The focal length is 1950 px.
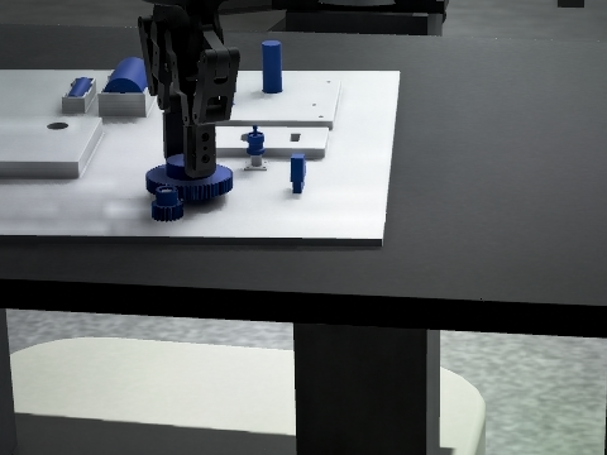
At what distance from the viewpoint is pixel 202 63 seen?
1.325m

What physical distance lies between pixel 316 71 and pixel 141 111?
18.5cm

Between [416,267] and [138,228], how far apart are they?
0.202 meters

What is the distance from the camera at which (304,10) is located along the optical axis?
190.7 centimetres

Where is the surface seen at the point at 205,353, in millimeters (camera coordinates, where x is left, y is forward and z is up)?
(127, 2530, -163)

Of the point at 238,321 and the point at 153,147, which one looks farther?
the point at 238,321

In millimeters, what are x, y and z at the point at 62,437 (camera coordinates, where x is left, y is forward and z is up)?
(287, 2321, -251)

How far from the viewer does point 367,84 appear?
165.7 cm

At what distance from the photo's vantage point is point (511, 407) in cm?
299.9

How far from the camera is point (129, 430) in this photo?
2336mm

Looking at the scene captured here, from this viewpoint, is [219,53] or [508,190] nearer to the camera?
[219,53]

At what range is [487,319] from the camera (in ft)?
4.137

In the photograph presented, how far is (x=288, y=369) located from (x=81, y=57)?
807 mm

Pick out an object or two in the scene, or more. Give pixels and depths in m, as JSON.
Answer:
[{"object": "small blue block", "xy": [296, 168], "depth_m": 1.412}, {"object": "thick blue cylinder", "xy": [133, 72], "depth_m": 1.595}, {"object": "small blue stepped cylinder", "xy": [254, 137], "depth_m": 1.456}, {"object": "small blue gear", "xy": [165, 207], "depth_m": 1.368}]

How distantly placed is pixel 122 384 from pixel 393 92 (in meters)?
0.925

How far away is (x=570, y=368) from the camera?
312.1 cm

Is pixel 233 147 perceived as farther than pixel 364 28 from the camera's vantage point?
No

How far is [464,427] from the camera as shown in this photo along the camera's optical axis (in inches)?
91.45
